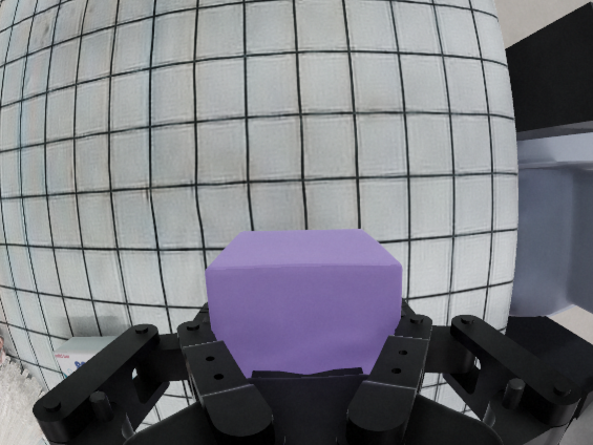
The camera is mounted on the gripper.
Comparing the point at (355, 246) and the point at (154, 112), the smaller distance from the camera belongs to the point at (355, 246).
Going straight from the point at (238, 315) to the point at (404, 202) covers 154 millimetres.
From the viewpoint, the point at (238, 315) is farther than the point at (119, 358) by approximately 29 millimetres.
